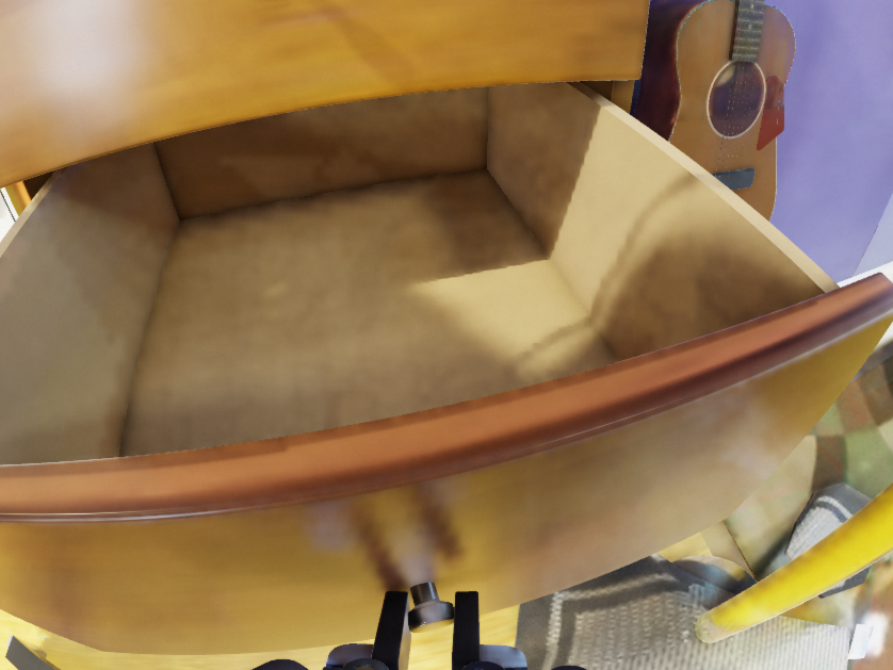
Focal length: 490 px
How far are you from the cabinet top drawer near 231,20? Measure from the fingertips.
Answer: 23.6cm
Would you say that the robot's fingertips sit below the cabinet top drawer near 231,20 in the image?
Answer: yes
